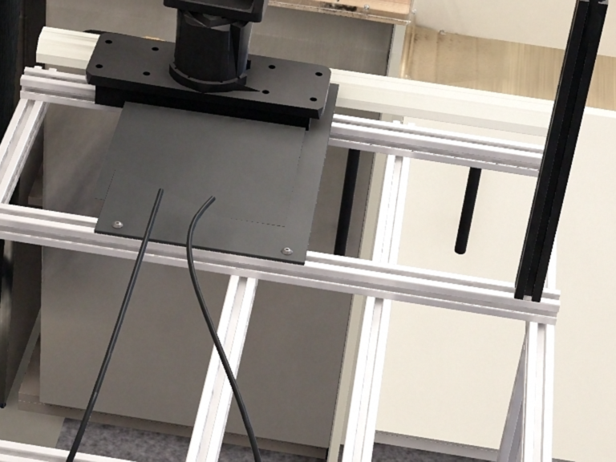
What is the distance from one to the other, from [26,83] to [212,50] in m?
0.171

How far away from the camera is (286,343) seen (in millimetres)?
2066

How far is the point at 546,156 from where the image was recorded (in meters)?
1.391

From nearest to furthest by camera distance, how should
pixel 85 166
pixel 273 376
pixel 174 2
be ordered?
pixel 174 2, pixel 85 166, pixel 273 376

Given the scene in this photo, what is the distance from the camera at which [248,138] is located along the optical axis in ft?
5.230

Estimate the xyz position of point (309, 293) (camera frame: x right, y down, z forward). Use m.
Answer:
(0.001, 0.065, 2.023)

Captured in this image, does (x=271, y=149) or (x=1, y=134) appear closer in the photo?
(x=271, y=149)

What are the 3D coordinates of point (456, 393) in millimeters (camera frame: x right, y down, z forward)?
(163, 178, 2135)

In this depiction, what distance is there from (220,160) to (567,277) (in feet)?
1.903

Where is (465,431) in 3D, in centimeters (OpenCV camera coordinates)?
(17.5, 22.2, 216.6)

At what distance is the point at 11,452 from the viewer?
4.228 ft

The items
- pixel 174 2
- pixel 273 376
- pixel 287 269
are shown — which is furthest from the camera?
pixel 273 376

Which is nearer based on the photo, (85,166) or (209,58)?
(209,58)

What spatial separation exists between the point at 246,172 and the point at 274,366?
22.18 inches

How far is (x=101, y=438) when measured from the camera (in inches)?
85.28

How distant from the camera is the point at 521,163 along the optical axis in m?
1.637

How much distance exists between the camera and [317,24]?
1831 mm

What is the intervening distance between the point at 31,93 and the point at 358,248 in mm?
460

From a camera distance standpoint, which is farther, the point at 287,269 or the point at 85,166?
the point at 85,166

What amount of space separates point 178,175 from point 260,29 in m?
0.336

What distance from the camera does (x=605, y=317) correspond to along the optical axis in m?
2.049

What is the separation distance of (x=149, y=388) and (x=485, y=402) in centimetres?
36.8

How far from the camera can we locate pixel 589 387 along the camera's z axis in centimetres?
210.8
